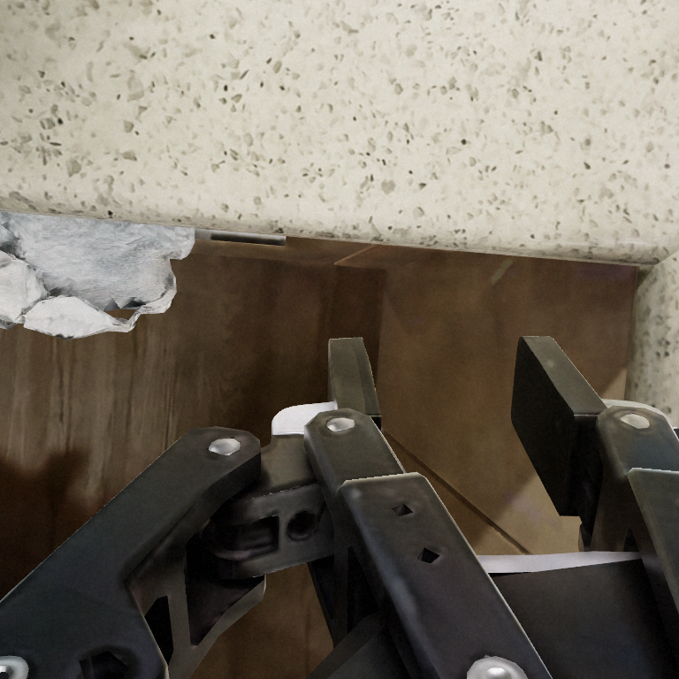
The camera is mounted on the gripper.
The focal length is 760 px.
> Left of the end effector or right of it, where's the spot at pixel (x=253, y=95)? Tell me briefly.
I'd say left.
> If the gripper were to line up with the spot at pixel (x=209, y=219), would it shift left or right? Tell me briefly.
left
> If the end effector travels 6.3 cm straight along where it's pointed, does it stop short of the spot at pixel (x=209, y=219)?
Yes
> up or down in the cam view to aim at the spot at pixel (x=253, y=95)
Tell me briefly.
It has to go up to point at the spot at pixel (x=253, y=95).
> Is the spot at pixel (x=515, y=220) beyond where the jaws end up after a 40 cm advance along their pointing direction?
No
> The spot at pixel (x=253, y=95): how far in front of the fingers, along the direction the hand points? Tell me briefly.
It's 16.4 cm.
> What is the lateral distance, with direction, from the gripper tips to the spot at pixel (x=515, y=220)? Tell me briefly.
About 6.0 cm to the right.
